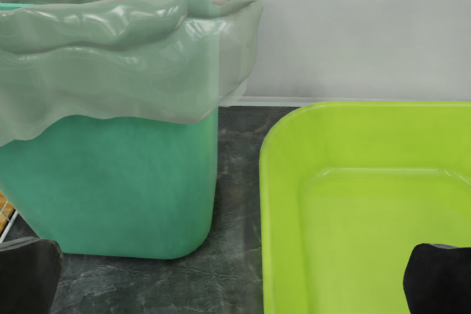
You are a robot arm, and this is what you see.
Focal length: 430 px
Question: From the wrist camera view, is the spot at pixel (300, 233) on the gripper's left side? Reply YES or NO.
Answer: NO.

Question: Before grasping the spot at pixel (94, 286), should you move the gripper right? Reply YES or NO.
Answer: NO.

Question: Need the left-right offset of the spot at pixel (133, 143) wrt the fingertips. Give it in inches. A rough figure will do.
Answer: Probably 2 inches left.

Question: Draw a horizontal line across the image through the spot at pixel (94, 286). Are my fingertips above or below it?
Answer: In the image, the fingertips are above the spot at pixel (94, 286).

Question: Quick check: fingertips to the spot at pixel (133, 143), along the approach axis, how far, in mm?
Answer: 152 millimetres more.

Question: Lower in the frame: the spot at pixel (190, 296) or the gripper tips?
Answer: The spot at pixel (190, 296) is lower in the frame.

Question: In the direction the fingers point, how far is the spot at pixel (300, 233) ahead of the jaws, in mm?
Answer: 227 millimetres or so.

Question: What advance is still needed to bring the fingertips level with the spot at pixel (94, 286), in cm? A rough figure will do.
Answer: Approx. 18 centimetres.

